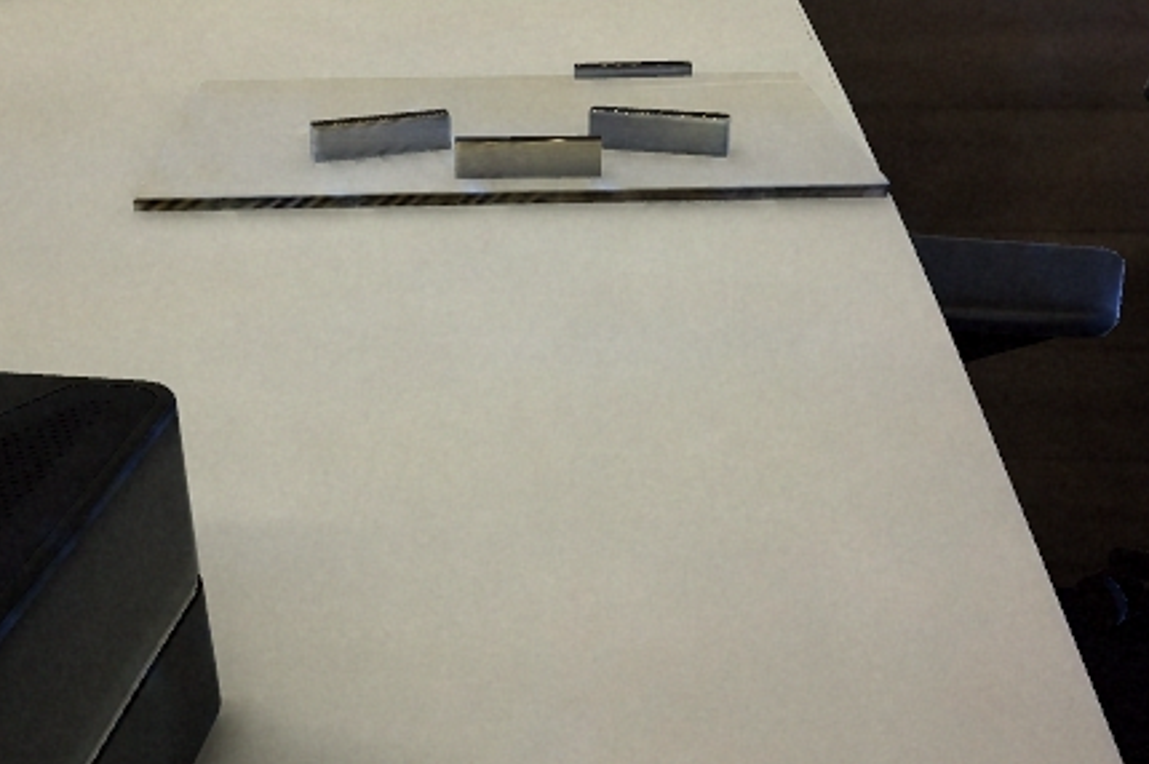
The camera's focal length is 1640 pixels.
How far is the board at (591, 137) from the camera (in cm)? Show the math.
Real size ≈ 29.6 cm
Endpoints: (165, 146), (847, 132)
Size in pixels = sqrt((847 - 165)^2 + (146 - 132)^2) = 682 px
Depth = focal length * real size / size in pixels = 1640 * 29.6 / 682 = 71.2 cm
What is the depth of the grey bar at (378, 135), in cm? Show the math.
Real size ≈ 6.0 cm
Endpoints: (310, 142), (451, 128)
Size in pixels = sqrt((451 - 310)^2 + (142 - 128)^2) = 142 px
Depth = focal length * real size / size in pixels = 1640 * 6.0 / 142 = 69.3 cm
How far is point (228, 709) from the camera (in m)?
0.34
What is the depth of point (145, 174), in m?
0.68
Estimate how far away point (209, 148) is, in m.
0.70
